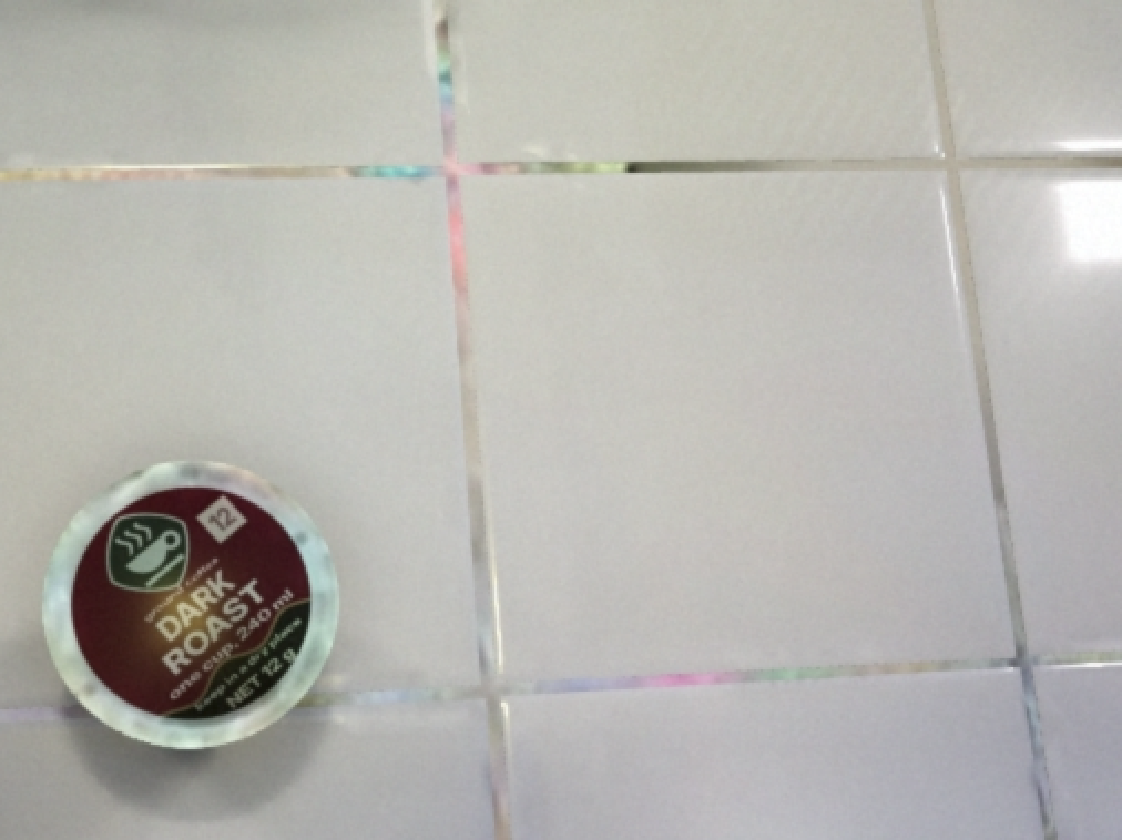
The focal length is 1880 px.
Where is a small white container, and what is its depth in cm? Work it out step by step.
Location: (209, 648)
Edges: (42, 605), (338, 605)
Apparent size = 338 - 42 = 296 px
Actual size ≈ 5.0 cm
Distance from the camera = focal length · actual size / apparent size = 1880 · 5.0 / 296 = 31.8 cm
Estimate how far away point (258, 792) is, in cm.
36.0
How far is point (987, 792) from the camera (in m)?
0.378
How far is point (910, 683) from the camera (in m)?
0.382
